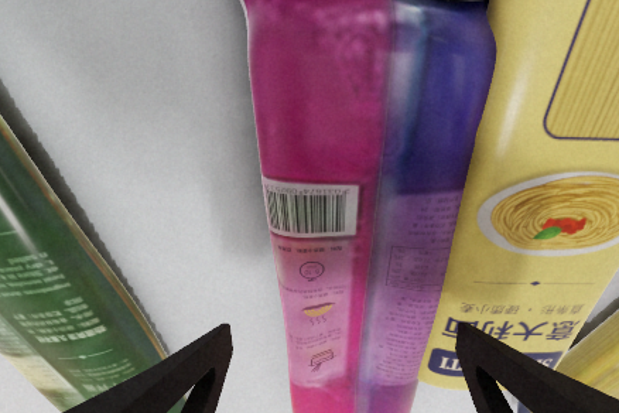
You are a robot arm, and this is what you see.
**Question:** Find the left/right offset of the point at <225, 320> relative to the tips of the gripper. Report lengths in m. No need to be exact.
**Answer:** left: 0.08 meters

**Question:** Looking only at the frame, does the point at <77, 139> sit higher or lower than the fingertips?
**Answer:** higher

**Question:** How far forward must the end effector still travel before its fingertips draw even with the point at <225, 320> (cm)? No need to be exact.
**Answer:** approx. 6 centimeters

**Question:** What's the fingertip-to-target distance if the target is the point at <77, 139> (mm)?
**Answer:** approx. 145 millimeters

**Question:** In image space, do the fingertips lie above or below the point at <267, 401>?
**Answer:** above

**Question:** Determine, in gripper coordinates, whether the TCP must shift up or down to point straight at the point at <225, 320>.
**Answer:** down

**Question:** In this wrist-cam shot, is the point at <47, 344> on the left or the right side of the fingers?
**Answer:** left

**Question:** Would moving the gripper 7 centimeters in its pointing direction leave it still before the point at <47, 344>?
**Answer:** no

